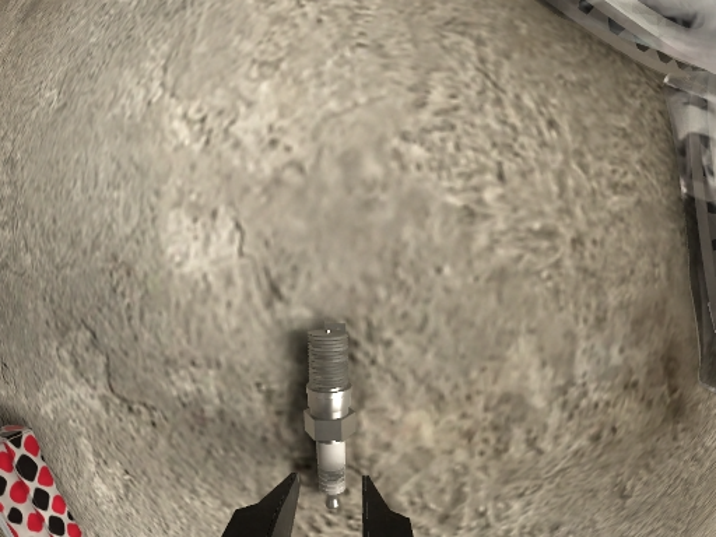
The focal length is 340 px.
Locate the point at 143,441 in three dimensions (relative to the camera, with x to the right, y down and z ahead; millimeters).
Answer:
(-99, 80, 120)

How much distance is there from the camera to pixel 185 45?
12.3 cm

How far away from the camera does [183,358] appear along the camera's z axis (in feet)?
0.396

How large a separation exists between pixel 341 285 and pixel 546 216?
3.41 inches

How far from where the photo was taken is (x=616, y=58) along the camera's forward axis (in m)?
0.123

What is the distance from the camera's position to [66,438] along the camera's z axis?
0.394ft

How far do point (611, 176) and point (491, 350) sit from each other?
0.325 ft

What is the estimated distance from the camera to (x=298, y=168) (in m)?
0.122

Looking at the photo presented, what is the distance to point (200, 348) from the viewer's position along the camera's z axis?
121mm

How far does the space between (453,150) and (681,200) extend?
14.0 cm

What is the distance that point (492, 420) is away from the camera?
12.0 cm

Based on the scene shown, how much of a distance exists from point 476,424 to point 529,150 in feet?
0.374

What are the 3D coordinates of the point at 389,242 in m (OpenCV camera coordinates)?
(0.011, -0.009, 0.121)

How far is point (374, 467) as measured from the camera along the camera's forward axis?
4.73 inches

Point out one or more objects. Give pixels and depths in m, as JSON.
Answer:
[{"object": "spark plug", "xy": [327, 425], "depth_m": 0.104}, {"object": "small red dotted carton", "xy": [34, 462], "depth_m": 0.110}]
